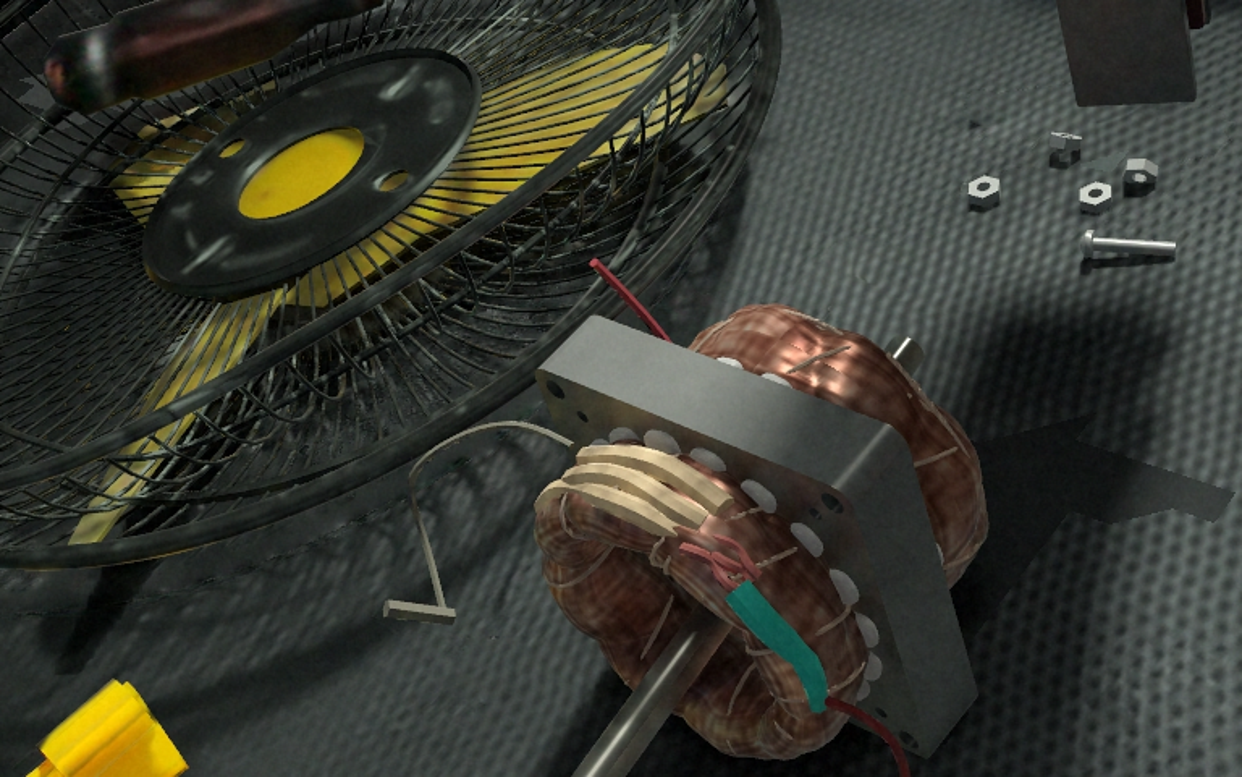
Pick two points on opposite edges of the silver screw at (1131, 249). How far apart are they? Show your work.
Real size ~ 2.0 cm
Endpoints: (1080, 242), (1167, 255)
Size in the image = sqrt((1167 - 1080)**2 + (255 - 242)**2) = 88 px
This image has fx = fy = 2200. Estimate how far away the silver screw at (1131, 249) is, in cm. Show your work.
Depth = focal length * real size / size in the image = 2200 * 2.0 / 88 = 50.0 cm
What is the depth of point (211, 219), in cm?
59.9
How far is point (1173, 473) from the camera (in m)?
0.464
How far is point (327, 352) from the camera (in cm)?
57.3
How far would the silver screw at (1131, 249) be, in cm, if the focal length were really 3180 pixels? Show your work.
Depth = focal length * real size / size in the image = 3180 * 2.0 / 88 = 72.3 cm
